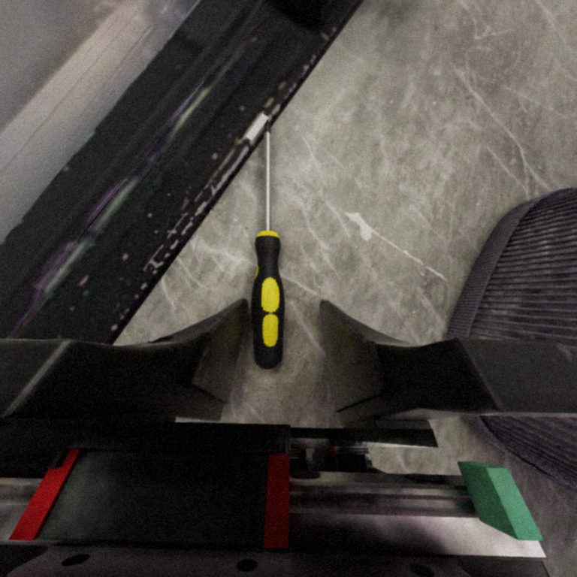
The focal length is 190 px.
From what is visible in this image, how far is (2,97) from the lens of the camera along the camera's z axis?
0.16m

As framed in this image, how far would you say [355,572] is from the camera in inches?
0.81

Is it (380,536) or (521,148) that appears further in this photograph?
(521,148)

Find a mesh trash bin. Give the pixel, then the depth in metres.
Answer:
(466, 298), 0.164 metres

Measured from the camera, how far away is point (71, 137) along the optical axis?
0.16 metres

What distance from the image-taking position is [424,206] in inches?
7.04

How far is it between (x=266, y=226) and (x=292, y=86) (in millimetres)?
148

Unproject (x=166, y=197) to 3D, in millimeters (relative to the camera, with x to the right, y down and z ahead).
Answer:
(-108, -80, 164)

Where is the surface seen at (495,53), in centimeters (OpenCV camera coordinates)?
(21.8, -24.7, 19.5)

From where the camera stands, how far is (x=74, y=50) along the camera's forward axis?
0.556 ft

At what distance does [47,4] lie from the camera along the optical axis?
0.567 feet

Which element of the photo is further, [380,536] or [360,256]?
[360,256]

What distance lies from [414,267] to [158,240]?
0.763 feet

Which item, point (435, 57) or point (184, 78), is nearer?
point (184, 78)

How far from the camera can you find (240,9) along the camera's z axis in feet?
0.59

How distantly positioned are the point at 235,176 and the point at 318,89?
12.0 centimetres

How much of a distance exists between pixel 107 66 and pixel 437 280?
363 mm

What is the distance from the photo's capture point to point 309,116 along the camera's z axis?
179 mm
